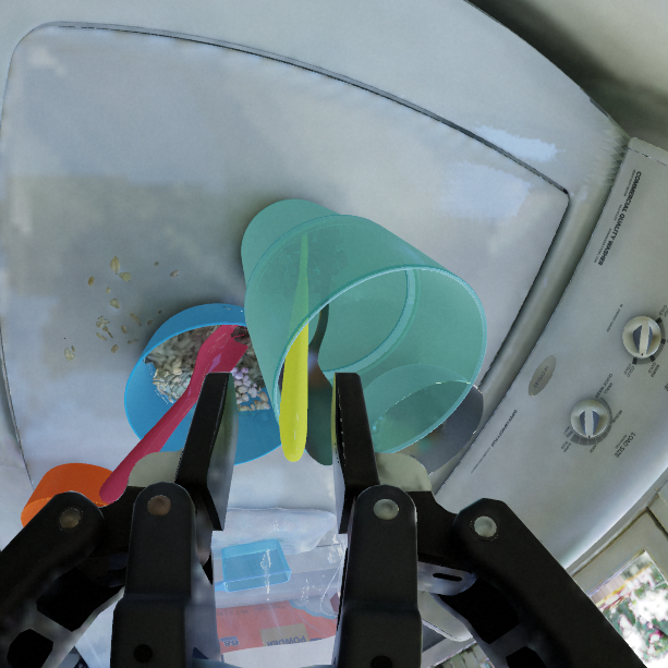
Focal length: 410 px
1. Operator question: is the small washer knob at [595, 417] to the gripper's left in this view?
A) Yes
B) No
B
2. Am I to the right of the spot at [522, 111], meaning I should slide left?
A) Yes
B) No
B
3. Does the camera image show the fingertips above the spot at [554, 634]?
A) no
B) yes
B
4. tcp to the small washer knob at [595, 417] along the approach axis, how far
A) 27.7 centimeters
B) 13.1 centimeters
B
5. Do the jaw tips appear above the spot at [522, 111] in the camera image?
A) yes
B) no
B
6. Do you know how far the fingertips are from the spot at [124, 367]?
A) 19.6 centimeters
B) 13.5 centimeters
A
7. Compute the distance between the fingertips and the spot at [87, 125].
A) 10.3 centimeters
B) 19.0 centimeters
B
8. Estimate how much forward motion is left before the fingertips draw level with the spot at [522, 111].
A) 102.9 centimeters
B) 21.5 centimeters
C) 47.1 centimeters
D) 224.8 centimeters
B
